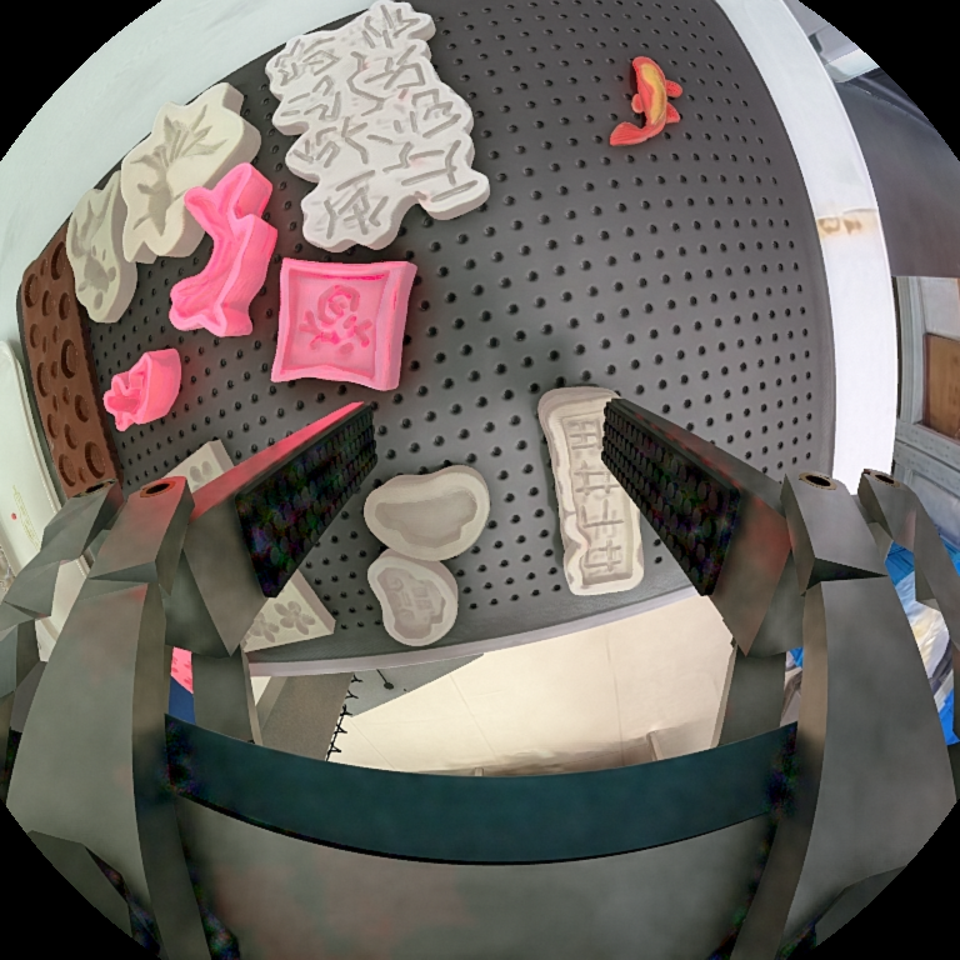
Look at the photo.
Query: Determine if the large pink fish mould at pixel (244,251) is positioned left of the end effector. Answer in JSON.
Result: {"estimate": true}
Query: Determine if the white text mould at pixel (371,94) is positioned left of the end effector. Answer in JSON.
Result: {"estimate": true}
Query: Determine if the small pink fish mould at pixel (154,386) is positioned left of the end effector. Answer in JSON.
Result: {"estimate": true}
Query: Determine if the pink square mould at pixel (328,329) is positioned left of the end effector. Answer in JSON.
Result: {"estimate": true}
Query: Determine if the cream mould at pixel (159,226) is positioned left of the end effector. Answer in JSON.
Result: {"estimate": true}
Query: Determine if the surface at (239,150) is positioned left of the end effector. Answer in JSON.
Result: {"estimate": true}
